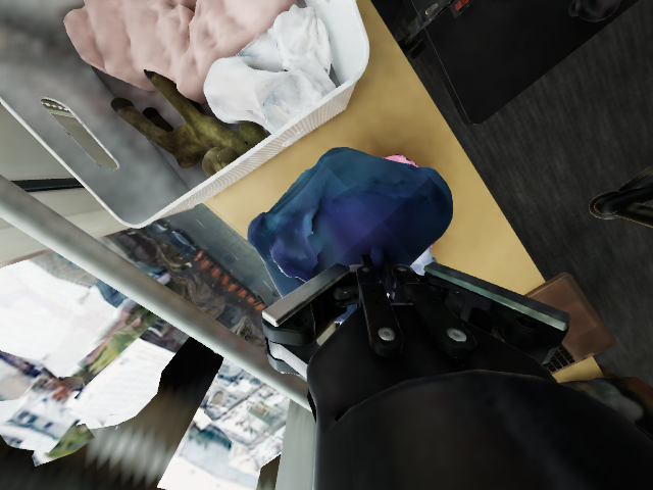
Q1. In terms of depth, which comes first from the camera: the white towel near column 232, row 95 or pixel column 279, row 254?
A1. Pixel column 279, row 254.

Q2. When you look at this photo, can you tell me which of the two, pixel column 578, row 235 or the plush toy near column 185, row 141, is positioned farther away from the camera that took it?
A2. Pixel column 578, row 235.

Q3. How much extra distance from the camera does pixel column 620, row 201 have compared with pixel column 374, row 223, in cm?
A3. 10.0 centimetres.

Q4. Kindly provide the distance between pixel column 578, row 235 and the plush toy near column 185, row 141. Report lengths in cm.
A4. 203.3 centimetres.

